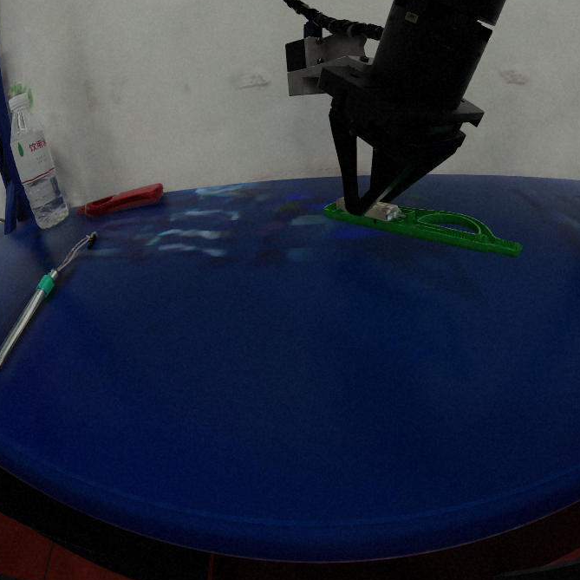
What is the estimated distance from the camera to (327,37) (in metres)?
0.17

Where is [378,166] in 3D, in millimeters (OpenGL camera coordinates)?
(65, 91, -214)

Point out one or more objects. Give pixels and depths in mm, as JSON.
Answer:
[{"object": "green lighter casing", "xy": [411, 224], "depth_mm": 206}, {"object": "metal tube", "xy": [51, 276], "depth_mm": 259}, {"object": "clear water bottle", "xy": [54, 211], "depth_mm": 388}]

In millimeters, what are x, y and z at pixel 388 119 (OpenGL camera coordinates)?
(44, 77, -124)

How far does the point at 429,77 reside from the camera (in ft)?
0.39

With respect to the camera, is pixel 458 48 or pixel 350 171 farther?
pixel 350 171

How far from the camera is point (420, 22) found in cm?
10.1

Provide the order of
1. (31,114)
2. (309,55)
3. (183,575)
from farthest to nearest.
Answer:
(183,575) > (31,114) > (309,55)

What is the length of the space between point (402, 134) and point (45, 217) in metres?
0.51

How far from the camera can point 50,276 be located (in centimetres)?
26.0

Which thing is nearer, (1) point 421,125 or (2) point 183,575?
(1) point 421,125

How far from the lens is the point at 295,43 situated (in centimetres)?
18.3

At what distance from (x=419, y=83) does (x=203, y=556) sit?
0.96 metres

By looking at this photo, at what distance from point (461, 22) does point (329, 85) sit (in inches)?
3.01

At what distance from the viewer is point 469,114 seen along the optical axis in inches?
5.68

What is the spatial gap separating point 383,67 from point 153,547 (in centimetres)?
103.5

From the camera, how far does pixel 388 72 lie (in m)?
0.13

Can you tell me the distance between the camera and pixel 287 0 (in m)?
0.16
